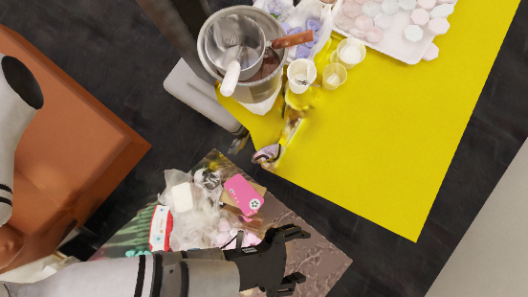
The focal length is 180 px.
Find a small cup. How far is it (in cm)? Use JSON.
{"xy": [331, 71], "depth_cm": 45.3}
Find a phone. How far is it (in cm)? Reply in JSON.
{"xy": [244, 192], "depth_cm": 67.9}
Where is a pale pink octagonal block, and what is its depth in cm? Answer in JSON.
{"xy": [436, 23], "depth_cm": 45.0}
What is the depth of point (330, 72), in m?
0.456
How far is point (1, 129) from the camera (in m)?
0.172
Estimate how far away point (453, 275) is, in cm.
119.4
